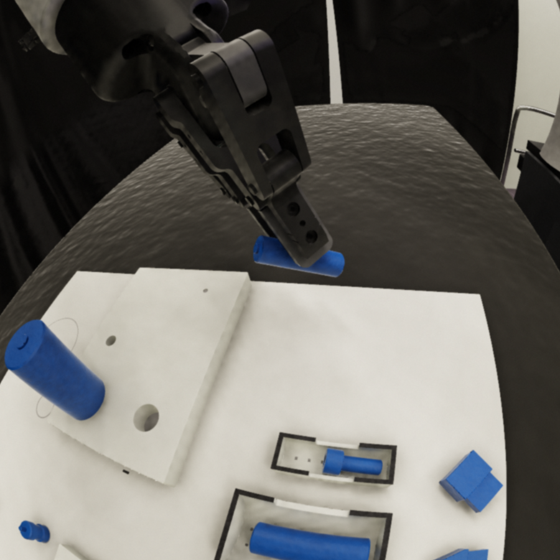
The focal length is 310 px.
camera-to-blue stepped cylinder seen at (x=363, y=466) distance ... 12 cm.
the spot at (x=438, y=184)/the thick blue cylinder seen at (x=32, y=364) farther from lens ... The spot at (x=438, y=184).
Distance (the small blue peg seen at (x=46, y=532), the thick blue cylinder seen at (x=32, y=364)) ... 11 cm.
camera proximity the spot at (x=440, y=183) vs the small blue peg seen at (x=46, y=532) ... The small blue peg seen at (x=46, y=532).
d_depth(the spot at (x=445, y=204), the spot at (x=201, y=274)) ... 5 cm.
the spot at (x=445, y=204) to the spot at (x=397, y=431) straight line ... 24 cm.
